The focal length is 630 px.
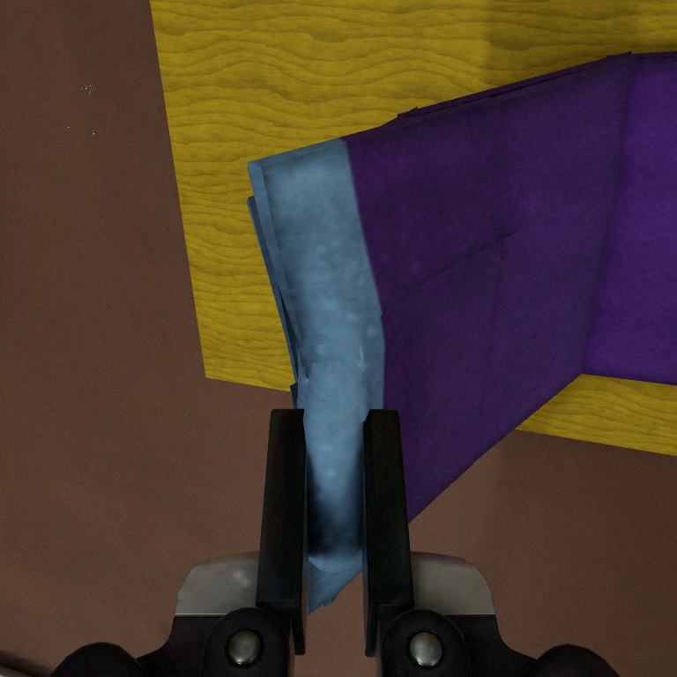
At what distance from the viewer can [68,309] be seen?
1.436ft

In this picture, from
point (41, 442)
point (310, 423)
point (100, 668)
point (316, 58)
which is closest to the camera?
point (100, 668)

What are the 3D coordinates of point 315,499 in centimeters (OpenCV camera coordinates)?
(-0.4, 2.8, 11.0)

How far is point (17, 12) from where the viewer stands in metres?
0.339

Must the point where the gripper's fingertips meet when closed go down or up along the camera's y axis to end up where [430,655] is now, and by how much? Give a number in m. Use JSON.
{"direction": "down", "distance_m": 0.021}

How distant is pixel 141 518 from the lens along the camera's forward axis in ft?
1.755

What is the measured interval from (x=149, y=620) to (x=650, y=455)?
491 millimetres

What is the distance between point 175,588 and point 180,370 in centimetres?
25.1

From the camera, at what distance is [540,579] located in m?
0.435

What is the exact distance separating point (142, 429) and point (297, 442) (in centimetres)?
39.6

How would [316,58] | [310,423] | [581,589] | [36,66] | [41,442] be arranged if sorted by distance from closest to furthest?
[310,423] → [316,58] → [36,66] → [581,589] → [41,442]

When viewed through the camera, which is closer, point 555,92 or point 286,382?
point 555,92

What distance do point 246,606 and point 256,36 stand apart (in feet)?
0.685

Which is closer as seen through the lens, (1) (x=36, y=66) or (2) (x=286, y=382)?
(2) (x=286, y=382)

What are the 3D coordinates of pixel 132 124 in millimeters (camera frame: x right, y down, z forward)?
(-116, -120, 352)

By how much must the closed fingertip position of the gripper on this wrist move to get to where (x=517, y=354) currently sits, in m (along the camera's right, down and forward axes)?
(0.058, -0.015, 0.077)

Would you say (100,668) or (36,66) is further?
(36,66)

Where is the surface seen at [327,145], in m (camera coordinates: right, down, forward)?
(-0.002, -0.038, 0.123)

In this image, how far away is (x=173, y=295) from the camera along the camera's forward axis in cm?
40.4

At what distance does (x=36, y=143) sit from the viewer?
37.7 cm

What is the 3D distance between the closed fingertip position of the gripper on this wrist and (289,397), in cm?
29.5

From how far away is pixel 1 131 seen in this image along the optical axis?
38.0 centimetres

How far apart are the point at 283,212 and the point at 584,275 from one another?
0.470 feet

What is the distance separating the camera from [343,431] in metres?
0.111

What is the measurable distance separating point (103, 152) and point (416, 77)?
0.714ft

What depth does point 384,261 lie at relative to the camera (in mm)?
135

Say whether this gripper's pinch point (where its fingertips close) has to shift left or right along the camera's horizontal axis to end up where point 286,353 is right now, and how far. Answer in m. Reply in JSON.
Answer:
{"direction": "left", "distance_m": 0.025}
